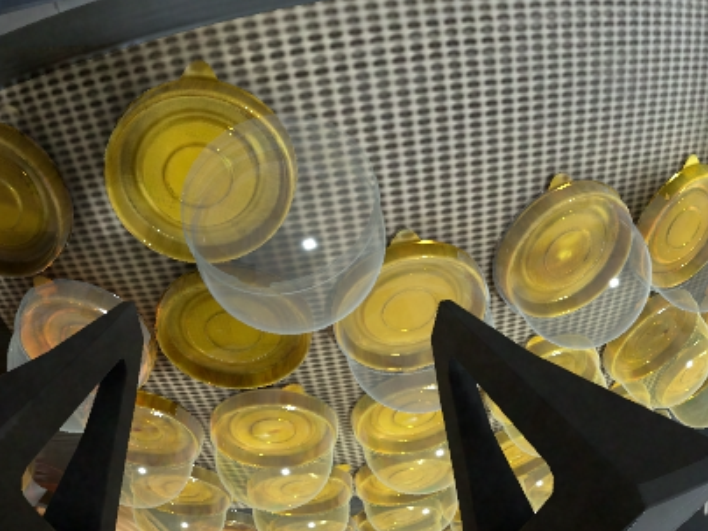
What's the move from fingertips to the clear dome @ (267, 438), per gripper axis?
a. 1.1 centimetres to the left, 11.2 centimetres down, 3.8 centimetres forward b. 1.1 centimetres to the left, 11.2 centimetres up, 3.8 centimetres forward
Answer: a.
gripper-frame offset to the clear plastic dome @ (284, 214)? [cm]
Answer: 0.0 centimetres to the left, 2.0 centimetres up, 1.9 centimetres forward
Determine, in the wrist camera frame, whether the TCP must shift up or down to point straight at the point at (610, 169).
a. down b. up
Answer: b.
The gripper needs to line up with the point at (514, 156); what side-to-side move does that take?
a. 8.7 centimetres to the right b. 8.7 centimetres to the left
Answer: a.
